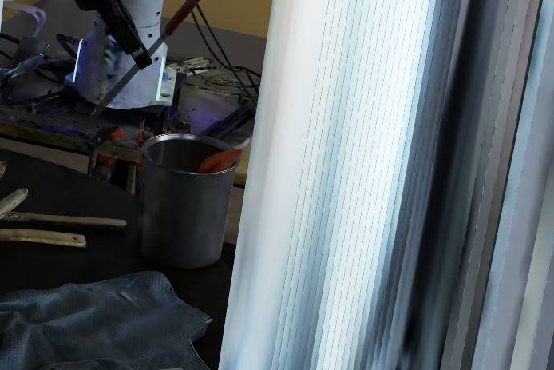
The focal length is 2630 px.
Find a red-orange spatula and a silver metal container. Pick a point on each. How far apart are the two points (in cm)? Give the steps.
Red-orange spatula: pixel (229, 156), depth ≈ 378.6 cm
Silver metal container: pixel (187, 225), depth ≈ 384.0 cm
Difference across the image ≈ 11.7 cm
Depth difference = 384.0 - 378.6 = 5.4 cm
Total distance = sqrt(difference across the image^2 + depth difference^2) = sqrt(11.7^2 + 5.4^2) = 12.9 cm
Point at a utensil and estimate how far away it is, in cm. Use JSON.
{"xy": [186, 8], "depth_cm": 379.1}
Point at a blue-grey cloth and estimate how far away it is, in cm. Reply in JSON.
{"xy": [23, 344], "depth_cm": 352.7}
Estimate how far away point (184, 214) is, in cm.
383.1
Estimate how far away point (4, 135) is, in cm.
443.1
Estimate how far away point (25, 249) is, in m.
3.858
